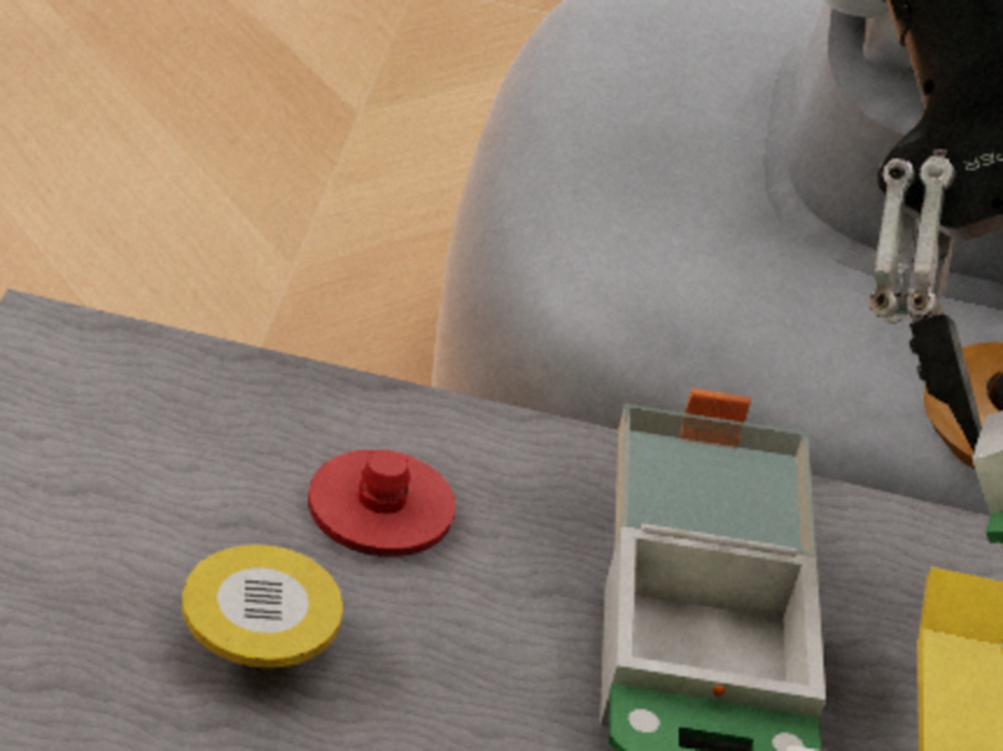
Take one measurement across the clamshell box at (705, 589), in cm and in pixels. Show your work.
True size ≈ 8.1 cm
Endpoints: (604, 586), (818, 594)
Size in the image = √((818 − 604)² + (594 − 586)²) = 214 px
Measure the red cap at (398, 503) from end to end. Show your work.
True size ≈ 6.0 cm
Endpoints: (307, 503), (454, 503)
Size in the image = 454 − 307 = 147 px
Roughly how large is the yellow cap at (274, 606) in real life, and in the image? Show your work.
True size ≈ 6.0 cm
Endpoints: (181, 606), (342, 606)
Size in the image = 342 − 181 = 161 px
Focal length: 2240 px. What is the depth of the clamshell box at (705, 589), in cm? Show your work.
Depth = focal length × true size ÷ size in the image = 2240 × 8.1 ÷ 214 = 84.8 cm
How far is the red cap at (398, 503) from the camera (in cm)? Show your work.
Depth = focal length × true size ÷ size in the image = 2240 × 6.0 ÷ 147 = 91.4 cm
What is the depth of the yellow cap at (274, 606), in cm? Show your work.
Depth = focal length × true size ÷ size in the image = 2240 × 6.0 ÷ 161 = 83.5 cm
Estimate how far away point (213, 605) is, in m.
0.83
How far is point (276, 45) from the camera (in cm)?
168.7
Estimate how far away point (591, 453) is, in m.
0.95
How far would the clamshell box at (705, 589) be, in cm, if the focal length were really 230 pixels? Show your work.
Depth = focal length × true size ÷ size in the image = 230 × 8.1 ÷ 214 = 8.7 cm
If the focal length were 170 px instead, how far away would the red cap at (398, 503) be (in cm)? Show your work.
Depth = focal length × true size ÷ size in the image = 170 × 6.0 ÷ 147 = 6.9 cm
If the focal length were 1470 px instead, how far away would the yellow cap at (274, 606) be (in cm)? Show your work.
Depth = focal length × true size ÷ size in the image = 1470 × 6.0 ÷ 161 = 54.8 cm
